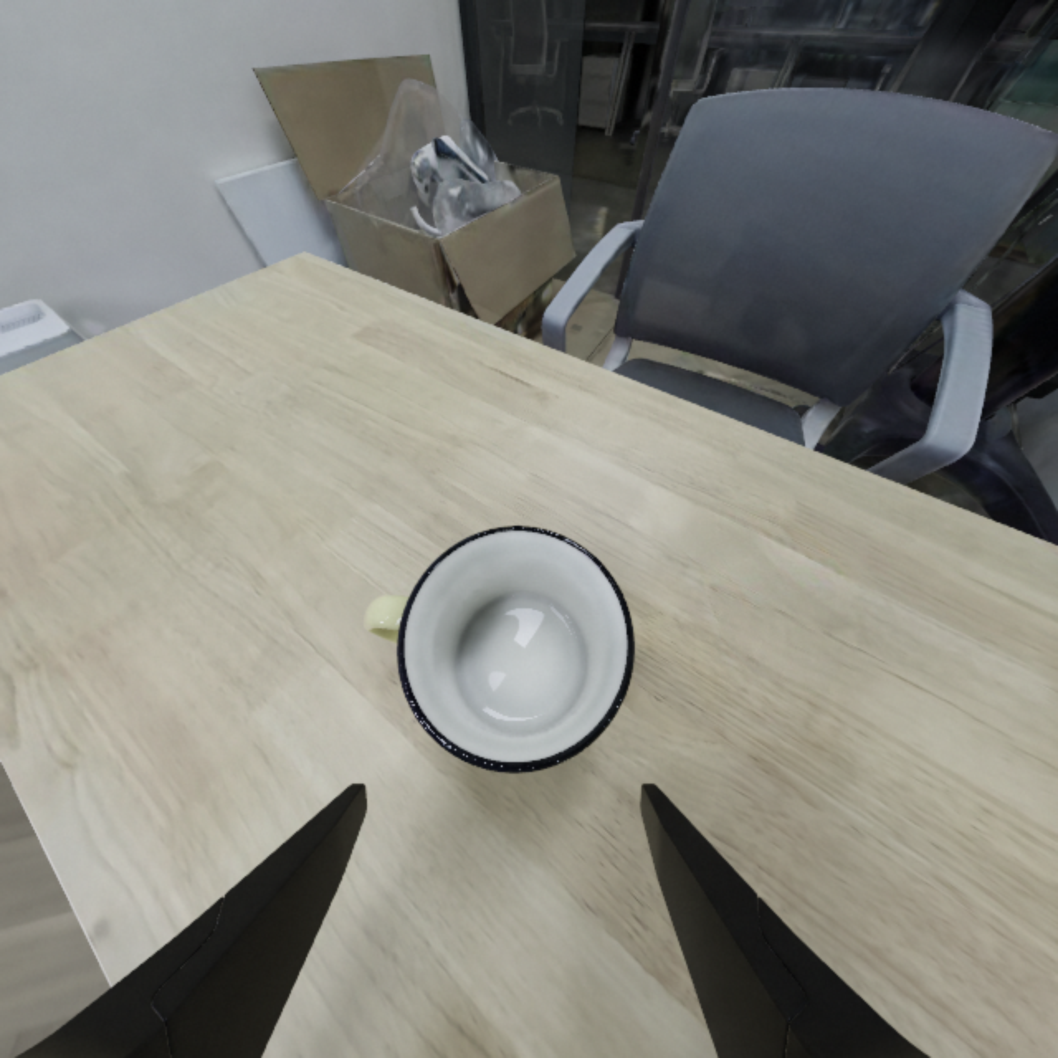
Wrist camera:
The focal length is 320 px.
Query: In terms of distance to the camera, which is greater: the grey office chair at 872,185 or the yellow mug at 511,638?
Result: Of the grey office chair at 872,185 and the yellow mug at 511,638, the one sitting further away is the grey office chair.
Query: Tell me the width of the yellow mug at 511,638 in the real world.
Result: In reality, the yellow mug at 511,638 is 9.4 centimeters wide.
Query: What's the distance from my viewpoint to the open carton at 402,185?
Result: Looking through the camera, the open carton at 402,185 is about 120.8 centimeters away.
